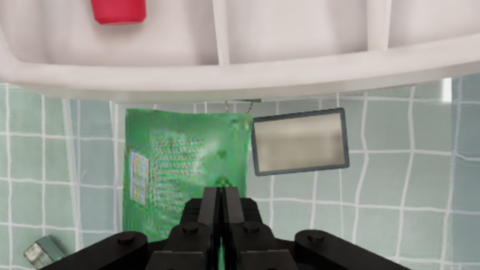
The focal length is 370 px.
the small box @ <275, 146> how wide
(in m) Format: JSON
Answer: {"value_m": 0.033}
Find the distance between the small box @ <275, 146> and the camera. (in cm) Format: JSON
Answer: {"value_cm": 20.4}
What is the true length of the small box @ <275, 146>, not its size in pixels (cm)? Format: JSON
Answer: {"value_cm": 5.1}
